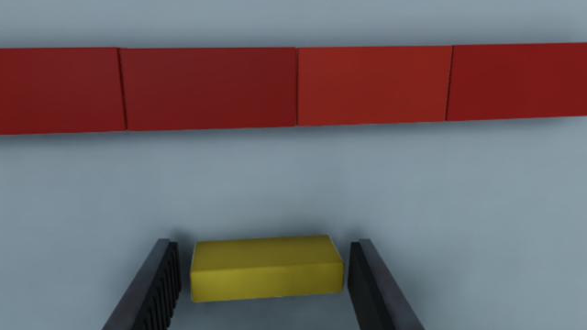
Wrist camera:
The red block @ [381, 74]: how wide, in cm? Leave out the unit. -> 2.7
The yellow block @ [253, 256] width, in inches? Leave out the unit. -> 0.9
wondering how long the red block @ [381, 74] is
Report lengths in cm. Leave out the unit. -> 5.5
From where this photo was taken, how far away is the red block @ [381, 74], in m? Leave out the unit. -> 0.127
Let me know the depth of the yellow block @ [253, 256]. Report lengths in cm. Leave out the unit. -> 13.8
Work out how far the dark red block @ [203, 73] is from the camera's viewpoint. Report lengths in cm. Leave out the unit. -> 12.1
